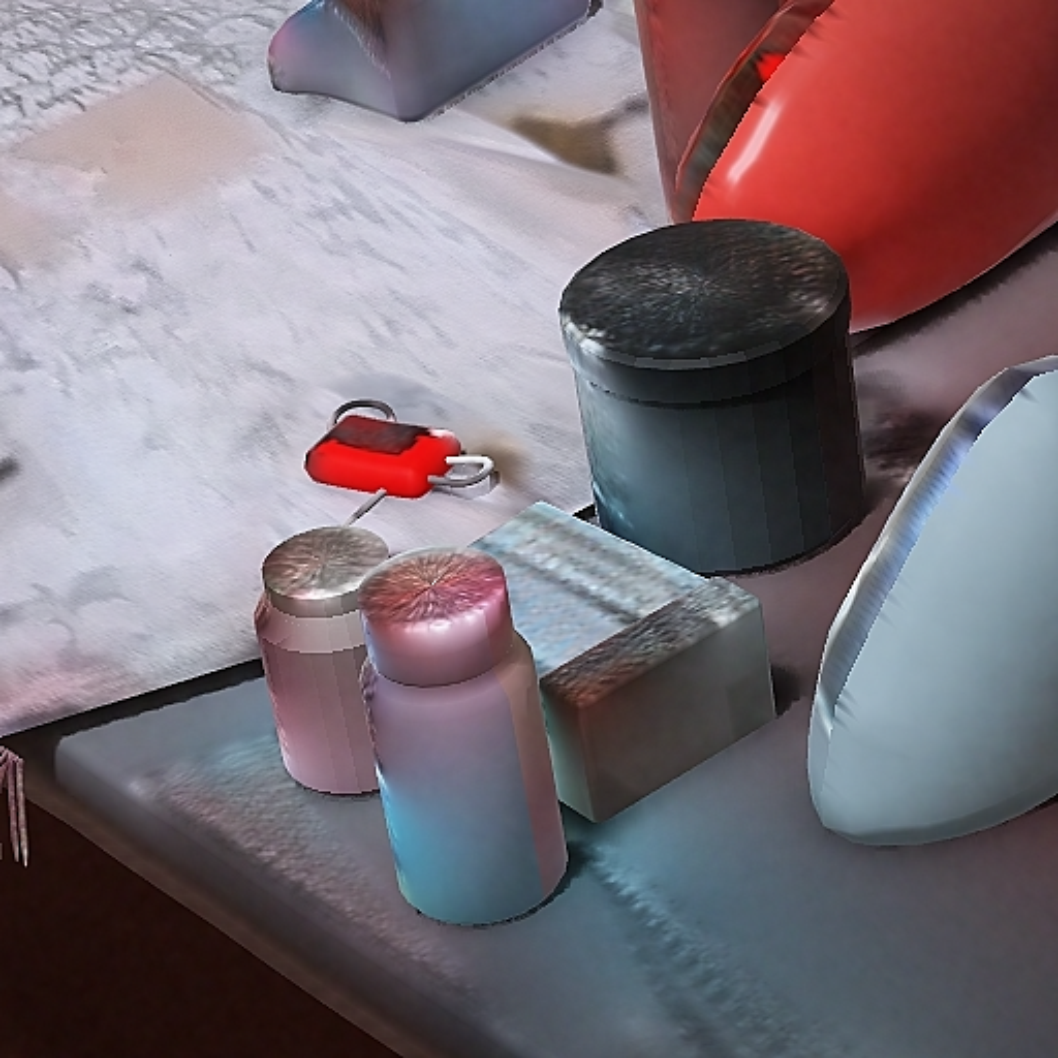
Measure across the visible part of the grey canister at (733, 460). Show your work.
Real size ~ 10.1 cm
Endpoints: (591, 481), (861, 442)
Size in the image = sqrt((861 - 591)**2 + (481 - 442)**2) = 273 px
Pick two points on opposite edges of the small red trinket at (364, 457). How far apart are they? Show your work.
Real size ~ 5.7 cm
Endpoints: (310, 476), (451, 429)
Size in the image = sqrt((451 - 310)**2 + (476 - 429)**2) = 149 px
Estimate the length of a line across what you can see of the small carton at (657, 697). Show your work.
Real size ~ 5.5 cm
Endpoints: (618, 632), (697, 764)
Size in the image = sqrt((697 - 618)**2 + (764 - 632)**2) = 154 px
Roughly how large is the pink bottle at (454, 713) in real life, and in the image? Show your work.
Real size ~ 12.8 cm
Endpoints: (421, 547), (496, 921)
Size in the image = sqrt((496 - 421)**2 + (921 - 547)**2) = 381 px
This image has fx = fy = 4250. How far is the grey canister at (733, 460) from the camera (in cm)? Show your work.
Distance = focal length * real size / size in the image = 4250 * 10.1 / 273 = 157.2 cm
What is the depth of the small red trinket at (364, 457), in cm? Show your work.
Distance = focal length * real size / size in the image = 4250 * 5.7 / 149 = 162.6 cm
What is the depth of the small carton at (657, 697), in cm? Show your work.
Distance = focal length * real size / size in the image = 4250 * 5.5 / 154 = 151.8 cm
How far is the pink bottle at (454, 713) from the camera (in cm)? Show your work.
Distance = focal length * real size / size in the image = 4250 * 12.8 / 381 = 142.8 cm
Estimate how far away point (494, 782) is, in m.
1.376
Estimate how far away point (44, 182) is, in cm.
189.2
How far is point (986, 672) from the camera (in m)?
1.379
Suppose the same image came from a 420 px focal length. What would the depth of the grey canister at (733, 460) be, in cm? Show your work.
Distance = focal length * real size / size in the image = 420 * 10.1 / 273 = 15.5 cm
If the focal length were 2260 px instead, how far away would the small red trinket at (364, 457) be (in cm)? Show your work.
Distance = focal length * real size / size in the image = 2260 * 5.7 / 149 = 86.5 cm
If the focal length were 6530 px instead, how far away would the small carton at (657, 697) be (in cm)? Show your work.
Distance = focal length * real size / size in the image = 6530 * 5.5 / 154 = 233.2 cm
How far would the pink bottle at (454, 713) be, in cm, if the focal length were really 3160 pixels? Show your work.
Distance = focal length * real size / size in the image = 3160 * 12.8 / 381 = 106.2 cm
